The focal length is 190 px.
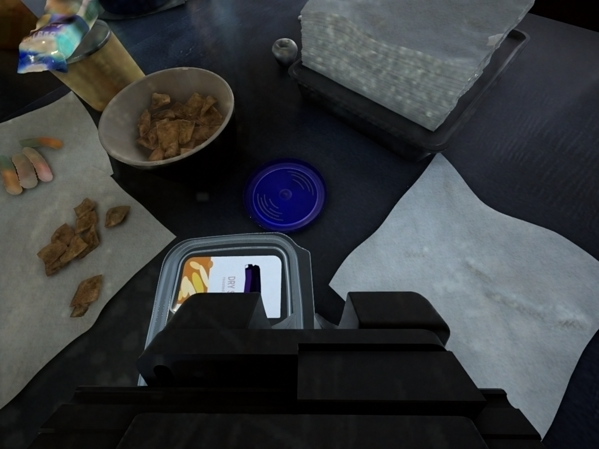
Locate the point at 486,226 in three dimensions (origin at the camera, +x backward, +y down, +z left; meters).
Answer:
(-0.172, 0.002, -0.172)

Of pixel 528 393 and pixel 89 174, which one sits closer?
pixel 528 393

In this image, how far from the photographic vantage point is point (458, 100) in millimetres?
197

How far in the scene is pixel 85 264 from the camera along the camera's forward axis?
177mm

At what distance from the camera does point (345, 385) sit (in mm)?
31

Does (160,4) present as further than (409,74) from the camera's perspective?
Yes

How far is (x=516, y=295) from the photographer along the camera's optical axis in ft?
0.500

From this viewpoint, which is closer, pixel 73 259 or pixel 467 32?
pixel 467 32

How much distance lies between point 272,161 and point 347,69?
0.121m

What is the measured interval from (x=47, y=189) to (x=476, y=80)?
0.497 meters

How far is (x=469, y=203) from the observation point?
17.9 centimetres

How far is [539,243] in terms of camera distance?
16.4 cm

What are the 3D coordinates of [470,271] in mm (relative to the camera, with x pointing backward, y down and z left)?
(-161, 40, -147)

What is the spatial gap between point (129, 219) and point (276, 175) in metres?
0.158

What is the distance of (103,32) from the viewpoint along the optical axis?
0.219 meters

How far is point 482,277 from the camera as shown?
0.519ft

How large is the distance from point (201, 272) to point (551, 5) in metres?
1.142
